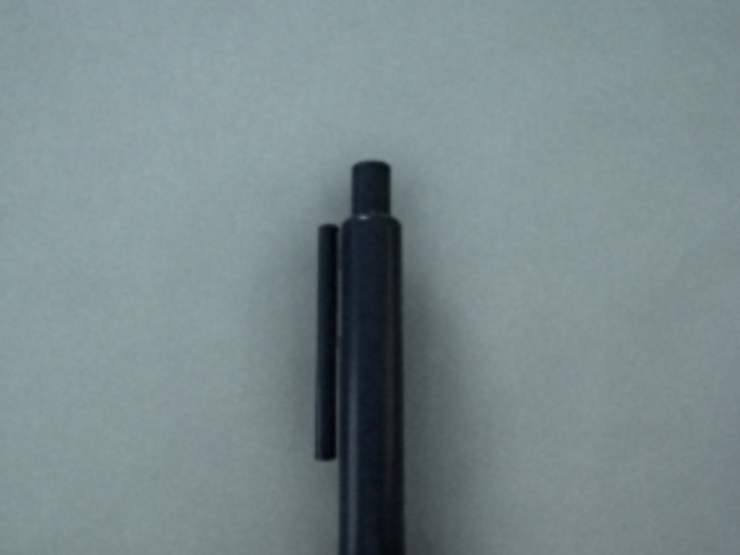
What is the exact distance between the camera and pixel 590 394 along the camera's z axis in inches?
4.29

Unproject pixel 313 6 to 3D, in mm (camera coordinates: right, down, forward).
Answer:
(-15, -66, 122)

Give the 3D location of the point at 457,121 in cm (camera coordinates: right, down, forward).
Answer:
(2.0, -3.6, 11.8)

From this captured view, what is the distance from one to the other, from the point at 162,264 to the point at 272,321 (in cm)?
2.8

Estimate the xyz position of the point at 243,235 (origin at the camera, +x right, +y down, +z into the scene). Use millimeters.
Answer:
(-29, -9, 112)

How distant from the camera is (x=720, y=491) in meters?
0.106

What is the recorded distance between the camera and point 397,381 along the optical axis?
0.299 ft

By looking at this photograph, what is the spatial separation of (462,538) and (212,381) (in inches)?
2.41

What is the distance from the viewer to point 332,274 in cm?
9.6

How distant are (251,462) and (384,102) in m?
0.086

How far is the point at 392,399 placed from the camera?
90mm

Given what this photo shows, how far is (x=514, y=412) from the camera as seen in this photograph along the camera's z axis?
0.354 ft

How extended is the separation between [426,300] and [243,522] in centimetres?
6.0

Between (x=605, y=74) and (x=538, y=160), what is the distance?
2.8cm

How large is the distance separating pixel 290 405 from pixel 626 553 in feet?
0.246

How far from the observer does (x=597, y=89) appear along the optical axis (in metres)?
0.121

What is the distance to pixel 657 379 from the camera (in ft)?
0.361

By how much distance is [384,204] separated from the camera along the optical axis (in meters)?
0.097
